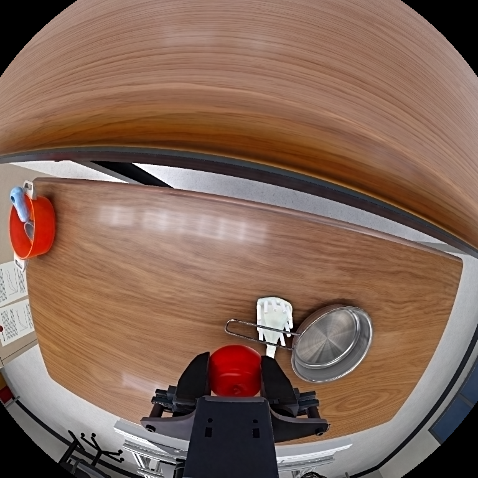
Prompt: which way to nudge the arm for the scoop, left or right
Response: Left

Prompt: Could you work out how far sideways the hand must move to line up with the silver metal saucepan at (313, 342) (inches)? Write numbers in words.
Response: Three inches right

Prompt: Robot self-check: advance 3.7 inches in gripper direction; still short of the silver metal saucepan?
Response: No

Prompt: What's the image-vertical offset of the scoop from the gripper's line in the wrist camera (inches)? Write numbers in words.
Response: Five inches up

